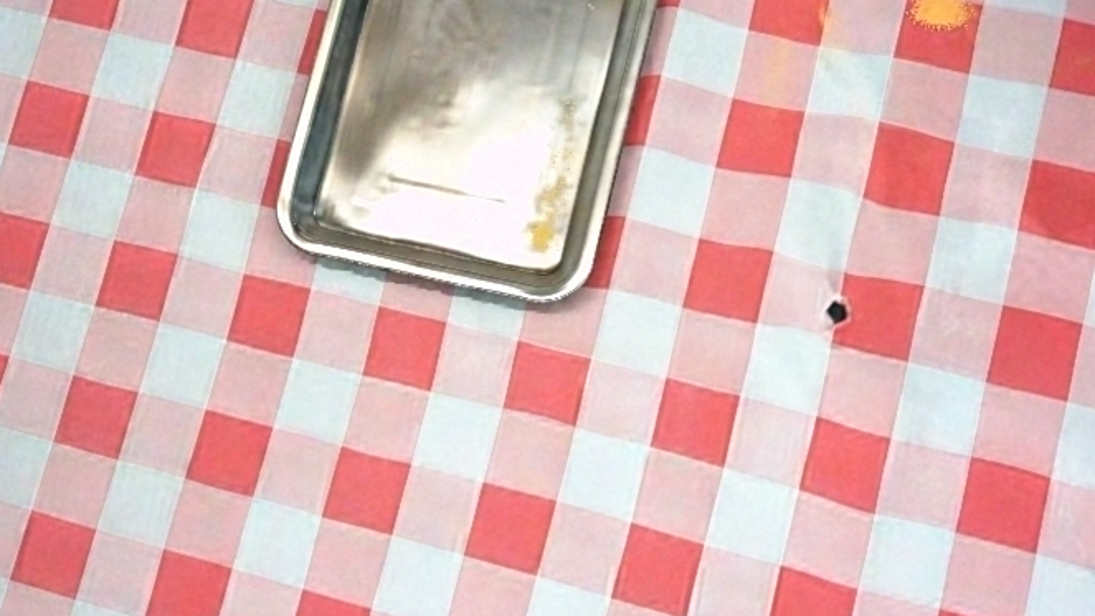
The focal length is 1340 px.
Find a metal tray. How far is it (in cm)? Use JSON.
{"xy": [474, 194], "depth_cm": 73.4}
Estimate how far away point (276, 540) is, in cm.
72.1
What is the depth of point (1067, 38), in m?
0.71
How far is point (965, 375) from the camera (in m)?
0.69
